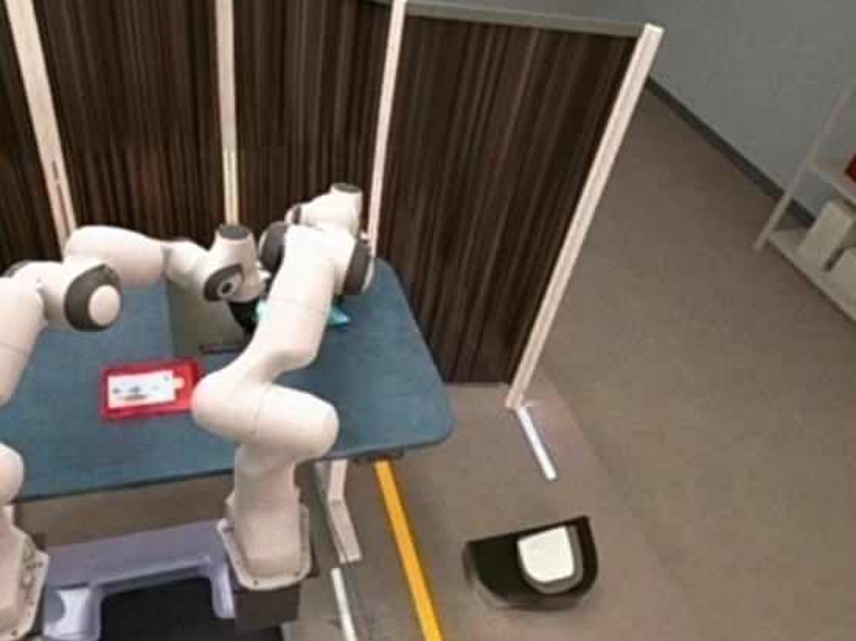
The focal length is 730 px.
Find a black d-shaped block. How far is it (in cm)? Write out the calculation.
Location: (497, 575)
Edges: (469, 586), (597, 558)
Span in the image = sqrt((597 - 469)**2 + (586 - 558)**2) = 131 px
Physical span ~ 41.5 cm
Depth = focal length * physical span / span in the image = 730 * 41.5 / 131 = 231.3 cm
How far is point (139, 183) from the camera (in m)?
2.141
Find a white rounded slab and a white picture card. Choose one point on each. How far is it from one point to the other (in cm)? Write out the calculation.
White rounded slab: pixel (546, 565), depth ~ 216.9 cm
White picture card: pixel (157, 384), depth ~ 170.7 cm
Gap in the image plane ~ 115.0 cm
Depth gap = 216.9 - 170.7 = 46.2 cm
Straight-line distance = sqrt(gap in the image plane**2 + depth gap**2) = sqrt(115.0**2 + 46.2**2) = 123.9 cm
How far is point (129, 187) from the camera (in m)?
2.146
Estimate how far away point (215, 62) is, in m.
2.026
